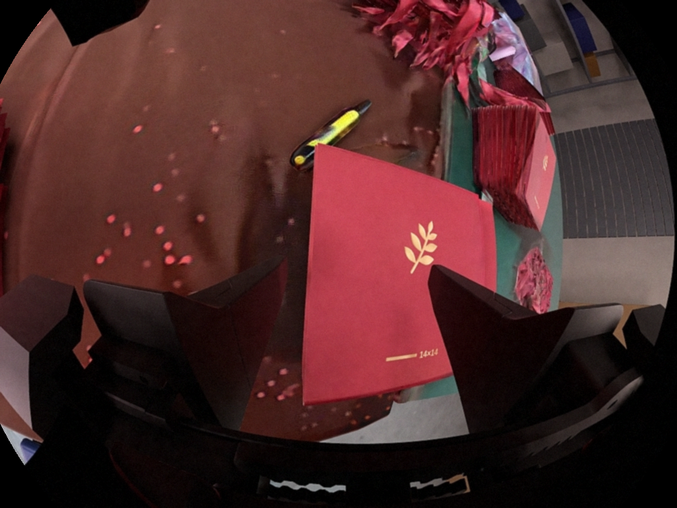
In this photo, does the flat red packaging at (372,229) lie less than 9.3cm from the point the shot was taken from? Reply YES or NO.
NO

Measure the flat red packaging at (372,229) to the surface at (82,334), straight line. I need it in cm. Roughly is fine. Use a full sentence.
The direct distance between the flat red packaging at (372,229) and the surface at (82,334) works out to 20cm.

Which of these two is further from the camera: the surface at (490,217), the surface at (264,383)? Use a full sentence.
Of the two, the surface at (490,217) and the surface at (264,383), the farther is the surface at (490,217).

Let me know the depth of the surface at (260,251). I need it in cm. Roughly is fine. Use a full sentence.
From the viewpoint of this photo, the surface at (260,251) is 17cm away.

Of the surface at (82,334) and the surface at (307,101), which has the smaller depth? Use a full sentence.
Between the surface at (82,334) and the surface at (307,101), the one more in the foreground is the surface at (82,334).

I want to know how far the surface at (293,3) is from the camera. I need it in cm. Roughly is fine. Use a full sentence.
The distance from the camera to the surface at (293,3) comes out to 18cm.

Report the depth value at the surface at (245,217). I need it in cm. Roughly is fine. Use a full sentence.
The surface at (245,217) lies at roughly 17cm from the camera.

